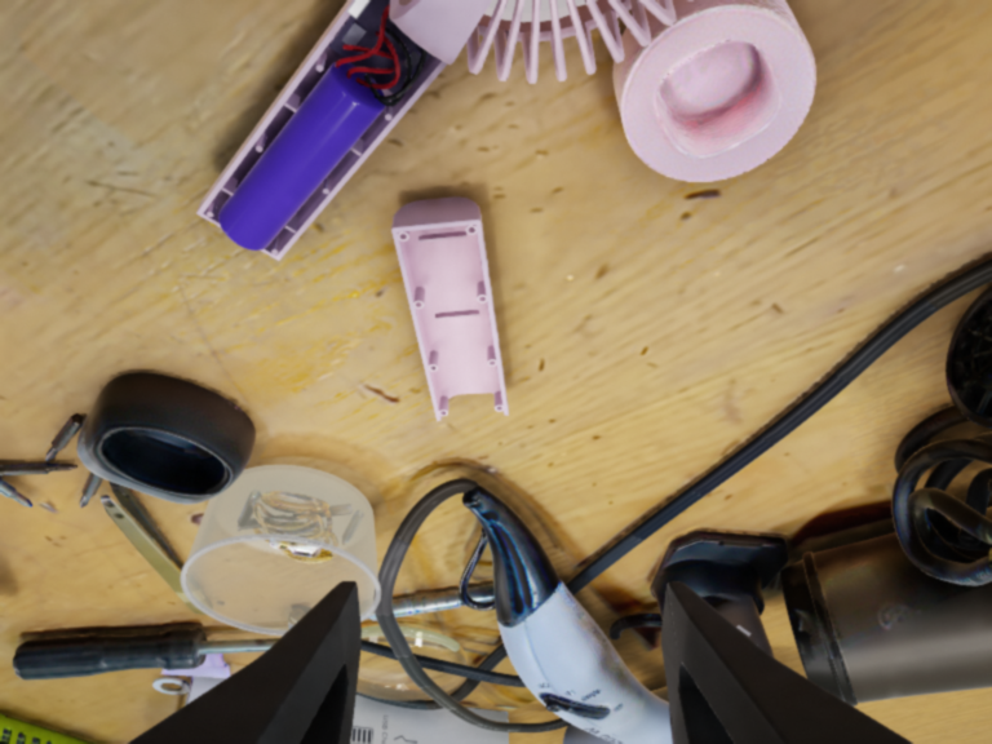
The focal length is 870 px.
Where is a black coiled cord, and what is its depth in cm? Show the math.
Pixel: (920, 537)
Endpoints: (941, 409), (941, 579)
Apparent size = 579 - 409 = 170 px
Real size ~ 5.6 cm
Depth = focal length * real size / apparent size = 870 * 5.6 / 170 = 28.7 cm
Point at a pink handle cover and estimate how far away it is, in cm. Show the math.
Pixel: (474, 361)
Endpoints: (412, 315), (493, 303)
Apparent size = sqrt((493 - 412)**2 + (315 - 303)**2) = 82 px
Real size ~ 2.3 cm
Depth = focal length * real size / apparent size = 870 * 2.3 / 82 = 24.4 cm
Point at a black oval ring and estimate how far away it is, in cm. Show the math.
Pixel: (191, 426)
Endpoints: (89, 410), (246, 465)
Apparent size = sqrt((246 - 89)**2 + (465 - 410)**2) = 166 px
Real size ~ 5.1 cm
Depth = focal length * real size / apparent size = 870 * 5.1 / 166 = 26.7 cm
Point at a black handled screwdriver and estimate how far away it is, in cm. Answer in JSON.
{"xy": [27, 663], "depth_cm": 38.3}
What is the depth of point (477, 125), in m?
0.21
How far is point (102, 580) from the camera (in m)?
0.36
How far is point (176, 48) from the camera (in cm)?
19.8
